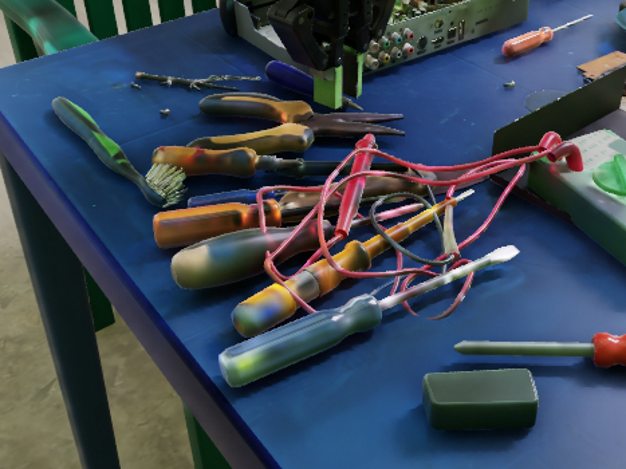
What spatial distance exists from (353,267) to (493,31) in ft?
1.29

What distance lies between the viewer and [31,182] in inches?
27.09

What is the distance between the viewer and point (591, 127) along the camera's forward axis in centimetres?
66.0

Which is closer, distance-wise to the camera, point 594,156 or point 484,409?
point 484,409

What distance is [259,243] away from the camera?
1.724 ft

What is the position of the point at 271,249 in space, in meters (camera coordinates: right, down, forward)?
(-0.025, 0.009, 0.529)

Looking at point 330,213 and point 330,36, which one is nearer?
point 330,213

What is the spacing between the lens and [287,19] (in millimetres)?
609

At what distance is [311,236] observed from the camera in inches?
21.48

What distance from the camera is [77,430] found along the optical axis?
1.04 metres

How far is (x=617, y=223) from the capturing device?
1.704 feet

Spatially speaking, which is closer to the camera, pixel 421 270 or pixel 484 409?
pixel 484 409

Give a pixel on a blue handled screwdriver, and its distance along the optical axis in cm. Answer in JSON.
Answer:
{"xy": [279, 70], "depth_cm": 73.5}

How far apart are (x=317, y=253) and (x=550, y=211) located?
167 millimetres

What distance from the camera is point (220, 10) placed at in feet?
2.71

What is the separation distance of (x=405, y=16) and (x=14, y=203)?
1.376ft

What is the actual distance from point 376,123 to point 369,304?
0.756ft

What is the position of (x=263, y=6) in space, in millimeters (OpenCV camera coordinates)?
(-48, -222, 833)
